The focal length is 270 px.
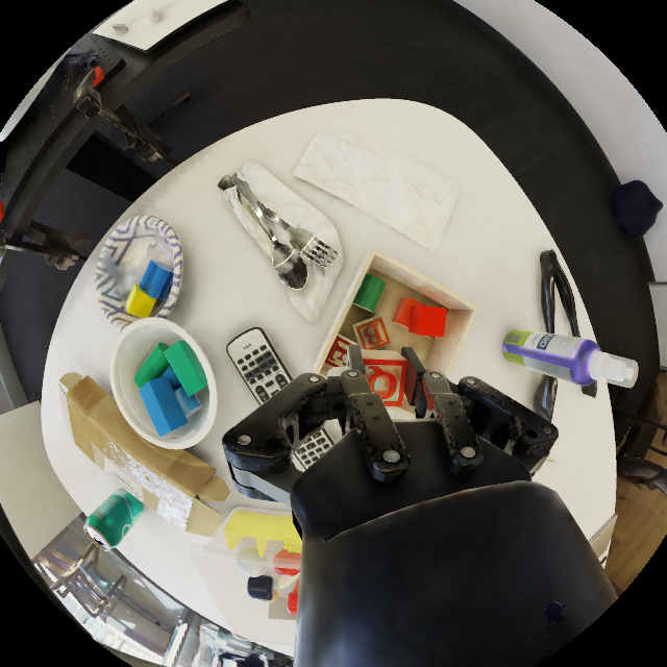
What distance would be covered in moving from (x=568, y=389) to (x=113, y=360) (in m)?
0.684

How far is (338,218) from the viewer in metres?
0.298

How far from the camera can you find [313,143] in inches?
11.09

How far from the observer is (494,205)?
0.991 feet

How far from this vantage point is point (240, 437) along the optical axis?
80 mm

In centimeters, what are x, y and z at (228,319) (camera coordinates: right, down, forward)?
(-12.6, -1.7, 30.5)

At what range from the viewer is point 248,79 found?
0.913 metres

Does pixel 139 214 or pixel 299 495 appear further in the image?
pixel 139 214

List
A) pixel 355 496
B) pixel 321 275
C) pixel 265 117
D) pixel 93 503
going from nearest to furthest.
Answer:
pixel 355 496, pixel 321 275, pixel 93 503, pixel 265 117

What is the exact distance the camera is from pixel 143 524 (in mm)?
333

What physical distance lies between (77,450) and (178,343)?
1.289 ft

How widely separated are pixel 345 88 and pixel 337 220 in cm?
126.9

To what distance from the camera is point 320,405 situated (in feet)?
0.393

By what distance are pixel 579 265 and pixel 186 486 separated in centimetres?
191.5

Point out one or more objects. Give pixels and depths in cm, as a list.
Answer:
- letter block (373,326): 27.7 cm
- spray bottle (563,356): 20.3 cm
- blue block (168,415): 24.4 cm
- green soda can (100,521): 22.0 cm
- metal cutlery (295,279): 28.8 cm
- cream napkin (319,274): 30.0 cm

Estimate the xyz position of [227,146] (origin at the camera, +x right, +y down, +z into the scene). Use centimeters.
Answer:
(-14.3, -25.4, 28.2)

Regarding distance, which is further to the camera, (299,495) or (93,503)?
(93,503)

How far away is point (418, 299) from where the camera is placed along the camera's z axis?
12.06 inches
